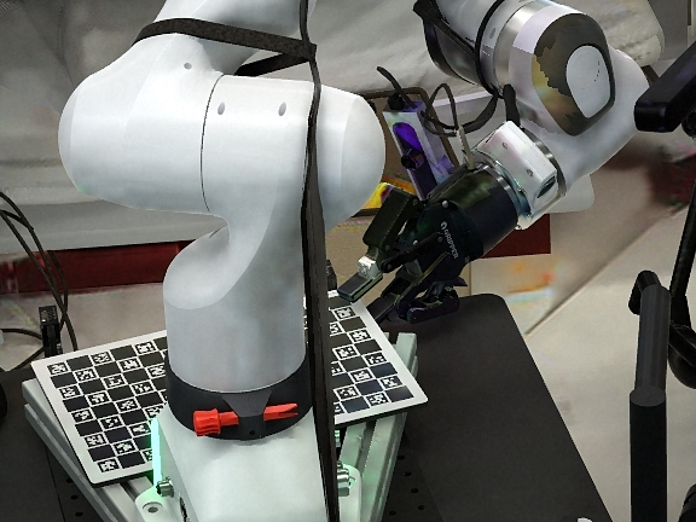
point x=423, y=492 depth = 2.95 metres.
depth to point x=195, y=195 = 2.68 metres.
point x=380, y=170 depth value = 2.68 metres.
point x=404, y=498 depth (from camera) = 2.95 metres.
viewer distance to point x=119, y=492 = 2.91 metres.
